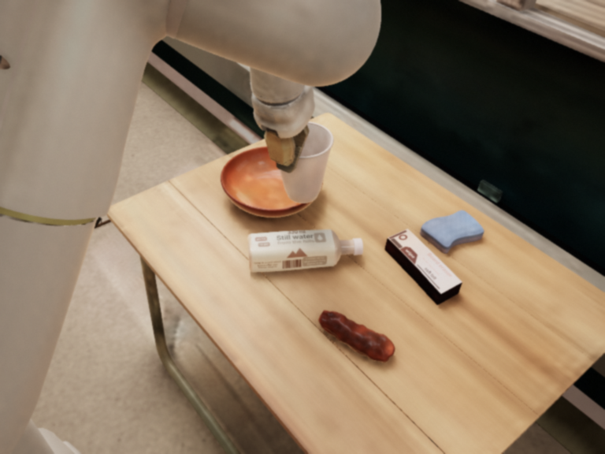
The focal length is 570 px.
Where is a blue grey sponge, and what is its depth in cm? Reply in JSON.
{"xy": [449, 236], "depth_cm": 108.1}
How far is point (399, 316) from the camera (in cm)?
96.7
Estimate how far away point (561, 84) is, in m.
1.06
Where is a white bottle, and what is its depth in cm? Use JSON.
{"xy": [266, 257], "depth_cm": 99.6}
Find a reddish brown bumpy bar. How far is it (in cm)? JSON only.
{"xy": [384, 351], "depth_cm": 88.2}
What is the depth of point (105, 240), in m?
1.69
